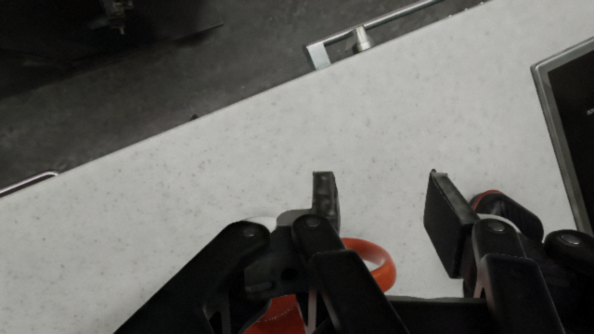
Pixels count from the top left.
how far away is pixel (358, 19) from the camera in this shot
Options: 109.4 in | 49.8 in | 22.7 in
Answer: 49.8 in
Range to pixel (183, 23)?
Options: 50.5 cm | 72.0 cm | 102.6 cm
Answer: 102.6 cm
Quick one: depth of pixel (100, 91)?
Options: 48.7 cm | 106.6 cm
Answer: 106.6 cm
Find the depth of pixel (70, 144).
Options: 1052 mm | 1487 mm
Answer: 1052 mm
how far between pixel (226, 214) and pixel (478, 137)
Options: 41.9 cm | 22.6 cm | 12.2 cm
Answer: 22.6 cm
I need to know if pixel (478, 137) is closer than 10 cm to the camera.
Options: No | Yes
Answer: No
